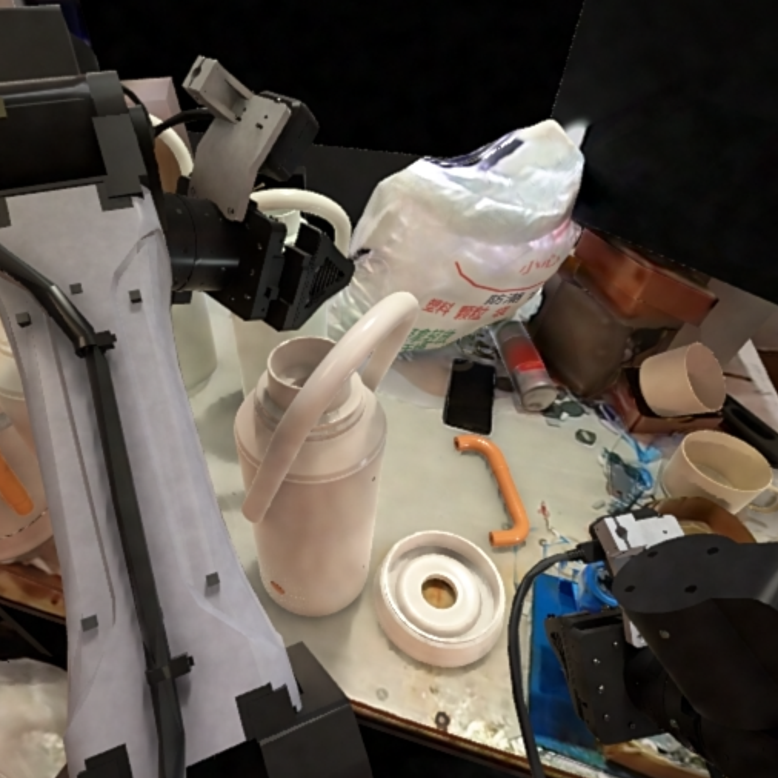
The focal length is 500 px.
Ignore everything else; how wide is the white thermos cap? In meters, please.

0.157 metres

